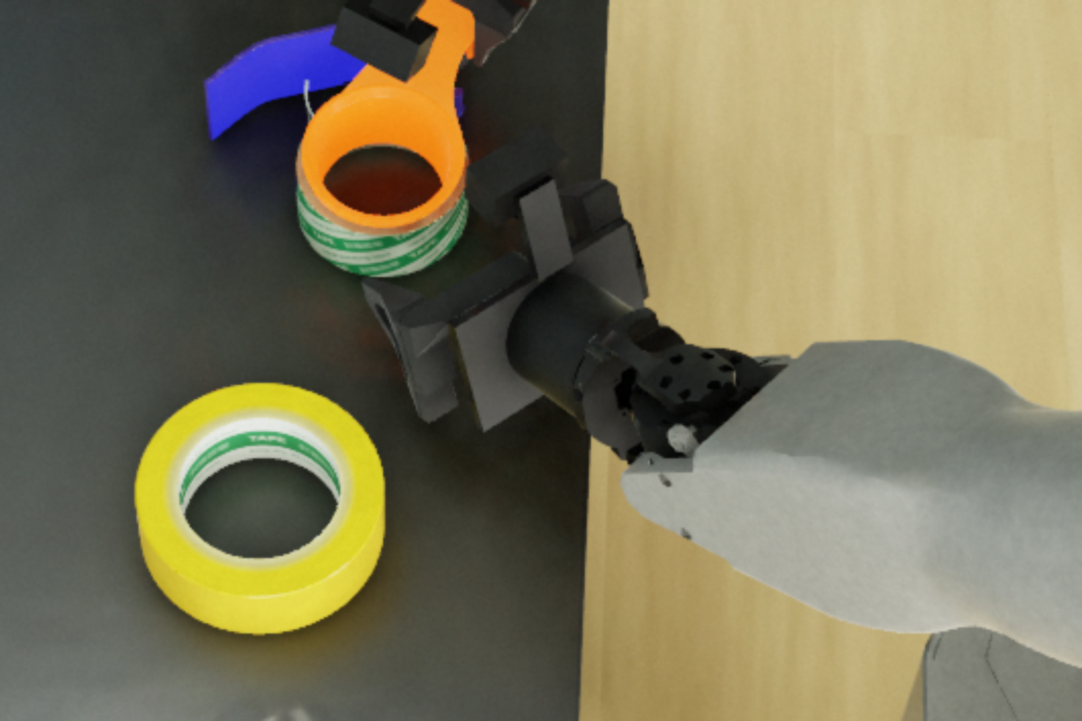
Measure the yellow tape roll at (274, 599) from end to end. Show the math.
Actual span ≈ 12.3 cm
Edges: (259, 382), (259, 633)
Apparent span = 633 - 382 = 251 px
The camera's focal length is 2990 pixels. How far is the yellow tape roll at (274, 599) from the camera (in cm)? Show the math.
Depth = focal length × actual span / apparent span = 2990 × 12.3 / 251 = 146.5 cm
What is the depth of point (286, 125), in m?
1.57
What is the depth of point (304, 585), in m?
1.38
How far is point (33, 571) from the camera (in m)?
1.43
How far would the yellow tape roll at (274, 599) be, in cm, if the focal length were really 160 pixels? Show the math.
Depth = focal length × actual span / apparent span = 160 × 12.3 / 251 = 7.8 cm
